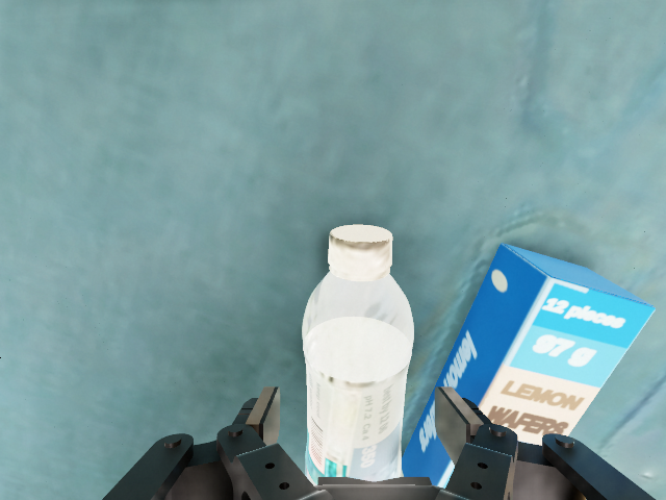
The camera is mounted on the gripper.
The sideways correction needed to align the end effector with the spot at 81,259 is 15.9 cm left.
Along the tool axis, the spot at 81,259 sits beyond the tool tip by 4.1 cm.
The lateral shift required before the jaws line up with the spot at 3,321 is 21.9 cm left.
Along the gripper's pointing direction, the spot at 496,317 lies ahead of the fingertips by 2.0 cm.
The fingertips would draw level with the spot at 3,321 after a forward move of 5.6 cm.
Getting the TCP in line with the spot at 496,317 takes 7.5 cm right and 3.8 cm up.
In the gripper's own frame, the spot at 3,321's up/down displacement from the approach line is 2.8 cm up.
